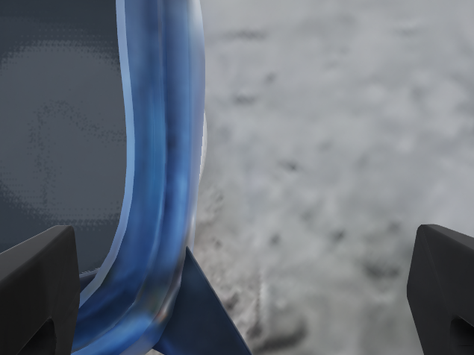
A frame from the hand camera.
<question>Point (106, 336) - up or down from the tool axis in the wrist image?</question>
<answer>down</answer>
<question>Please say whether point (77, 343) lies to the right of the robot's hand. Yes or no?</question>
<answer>no</answer>
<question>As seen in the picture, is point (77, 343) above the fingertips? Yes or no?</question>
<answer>no</answer>
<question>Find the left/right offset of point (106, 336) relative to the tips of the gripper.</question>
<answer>left by 1.2 inches</answer>
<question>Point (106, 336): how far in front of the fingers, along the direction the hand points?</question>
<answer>1.1 inches</answer>
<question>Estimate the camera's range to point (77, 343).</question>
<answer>4.6 inches</answer>
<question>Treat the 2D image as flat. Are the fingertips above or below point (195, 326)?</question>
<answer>above</answer>
